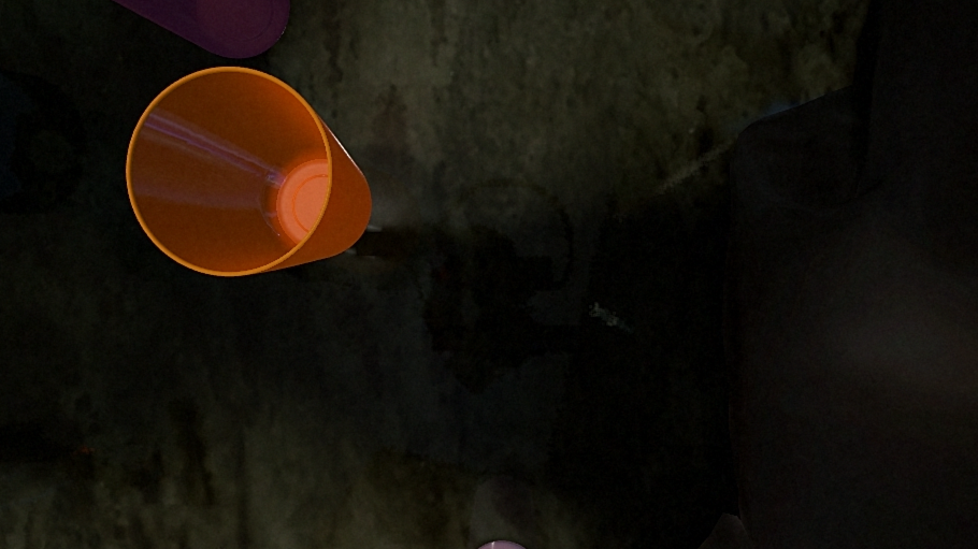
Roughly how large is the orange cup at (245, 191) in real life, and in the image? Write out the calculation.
Physical size: about 8.0 cm
Endpoints: (167, 87), (300, 264)
Size in the image = sqrt((300 - 167)^2 + (264 - 87)^2) = 221 px
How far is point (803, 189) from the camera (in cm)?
20.0
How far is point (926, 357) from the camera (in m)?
0.19
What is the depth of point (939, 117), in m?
0.17
